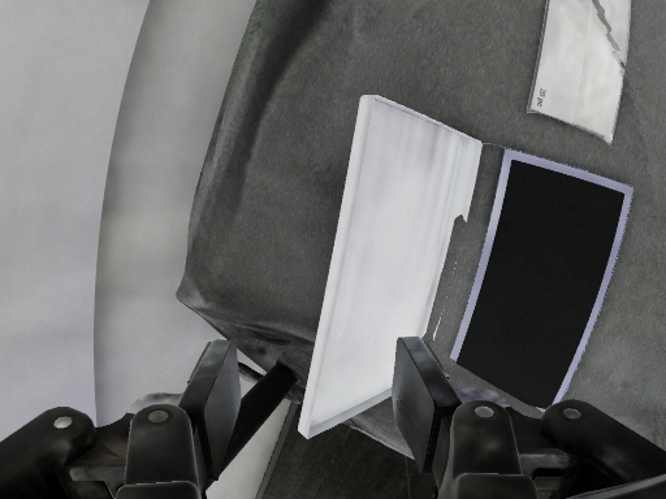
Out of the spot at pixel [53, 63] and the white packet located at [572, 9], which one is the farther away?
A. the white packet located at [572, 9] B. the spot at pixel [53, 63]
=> A. the white packet located at [572, 9]
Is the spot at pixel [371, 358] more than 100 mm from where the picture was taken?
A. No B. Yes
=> B. Yes
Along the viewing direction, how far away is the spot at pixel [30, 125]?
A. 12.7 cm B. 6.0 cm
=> A. 12.7 cm
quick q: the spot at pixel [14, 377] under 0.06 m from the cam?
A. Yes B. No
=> B. No
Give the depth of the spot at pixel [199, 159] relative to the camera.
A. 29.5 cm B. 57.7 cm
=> A. 29.5 cm
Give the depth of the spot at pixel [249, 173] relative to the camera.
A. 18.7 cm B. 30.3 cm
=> B. 30.3 cm
